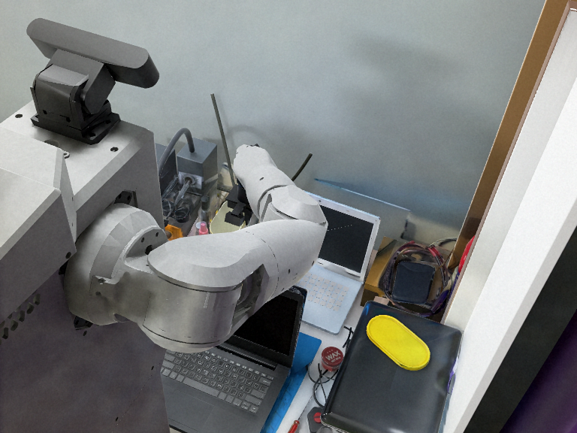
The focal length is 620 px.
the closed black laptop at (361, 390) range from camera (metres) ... 1.34
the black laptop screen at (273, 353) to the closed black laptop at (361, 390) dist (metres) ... 0.27
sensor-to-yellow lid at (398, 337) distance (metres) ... 1.44
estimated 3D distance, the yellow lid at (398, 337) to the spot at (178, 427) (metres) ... 0.54
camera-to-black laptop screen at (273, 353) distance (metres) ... 1.52
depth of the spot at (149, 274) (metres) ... 0.71
